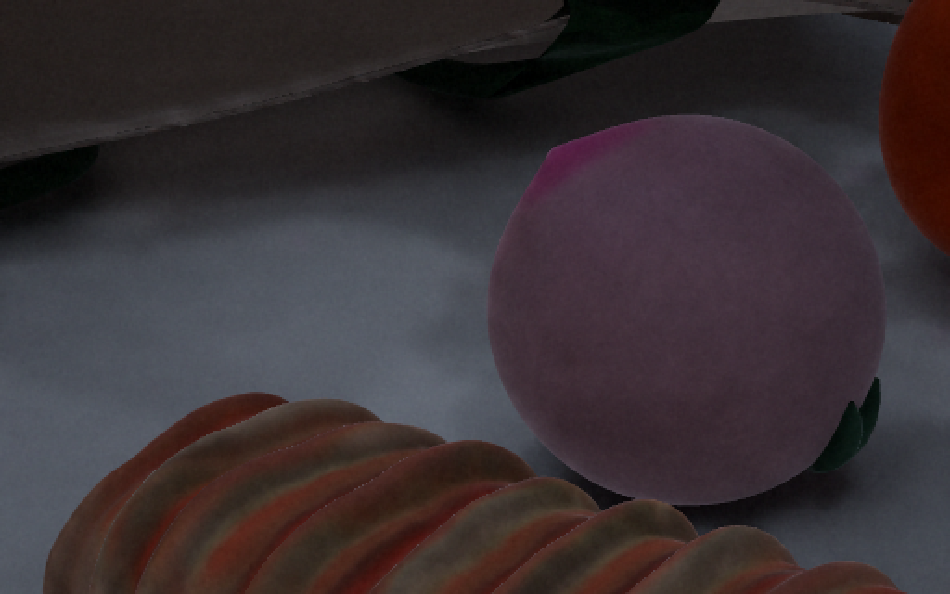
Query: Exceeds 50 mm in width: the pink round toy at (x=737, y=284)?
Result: yes
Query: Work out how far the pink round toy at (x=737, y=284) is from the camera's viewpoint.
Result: approximately 461 mm
